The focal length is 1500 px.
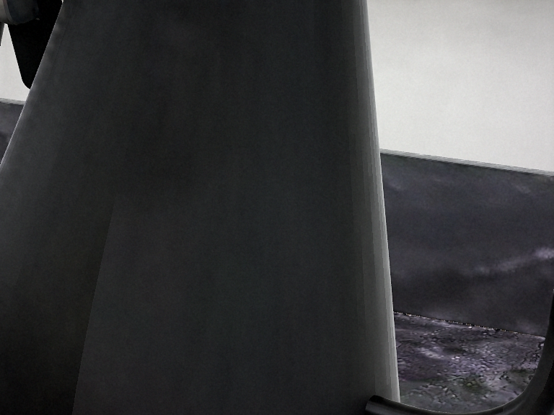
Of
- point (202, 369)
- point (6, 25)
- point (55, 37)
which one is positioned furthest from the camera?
point (6, 25)

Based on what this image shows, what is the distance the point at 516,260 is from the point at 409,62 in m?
0.139

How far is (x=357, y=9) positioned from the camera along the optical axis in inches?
16.21

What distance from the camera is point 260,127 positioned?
38.8cm

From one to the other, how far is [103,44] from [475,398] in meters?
0.423

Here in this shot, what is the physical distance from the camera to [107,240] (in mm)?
386

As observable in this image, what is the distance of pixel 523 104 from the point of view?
0.908 metres

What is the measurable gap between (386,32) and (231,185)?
0.558 m

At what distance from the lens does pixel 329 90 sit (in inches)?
15.73

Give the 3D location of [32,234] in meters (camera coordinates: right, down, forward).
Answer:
(-0.065, 0.007, 0.396)

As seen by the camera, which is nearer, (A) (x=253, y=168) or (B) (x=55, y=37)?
(A) (x=253, y=168)

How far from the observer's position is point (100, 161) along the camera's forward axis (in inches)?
15.33

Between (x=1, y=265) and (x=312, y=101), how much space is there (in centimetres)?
9.4

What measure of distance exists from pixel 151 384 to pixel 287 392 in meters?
0.036

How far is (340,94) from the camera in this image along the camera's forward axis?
40.3 centimetres

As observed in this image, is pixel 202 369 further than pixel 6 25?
No

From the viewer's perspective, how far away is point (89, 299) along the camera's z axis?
1.264ft

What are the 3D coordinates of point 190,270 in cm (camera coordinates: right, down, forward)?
(-2.2, 1.6, 38.4)

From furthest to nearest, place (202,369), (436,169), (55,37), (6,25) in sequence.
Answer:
(6,25)
(436,169)
(55,37)
(202,369)

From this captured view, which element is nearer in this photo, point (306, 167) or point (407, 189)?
point (306, 167)

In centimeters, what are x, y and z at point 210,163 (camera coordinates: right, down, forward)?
(-1.7, -1.1, 38.5)

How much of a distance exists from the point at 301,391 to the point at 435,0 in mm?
557

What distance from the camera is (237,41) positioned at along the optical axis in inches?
15.23
